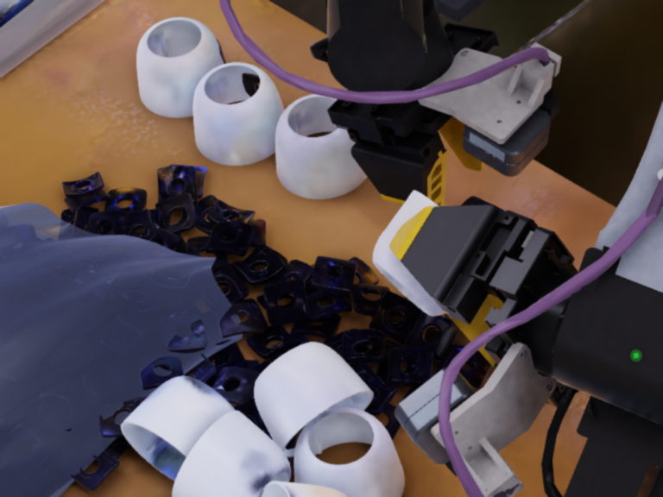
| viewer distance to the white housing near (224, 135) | 151 cm |
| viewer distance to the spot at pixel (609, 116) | 182 cm |
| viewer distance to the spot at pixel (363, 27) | 125 cm |
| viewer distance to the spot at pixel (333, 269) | 144 cm |
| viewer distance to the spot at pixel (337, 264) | 143 cm |
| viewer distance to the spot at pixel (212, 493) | 128 cm |
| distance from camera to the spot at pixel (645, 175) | 105 cm |
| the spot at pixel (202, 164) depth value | 154 cm |
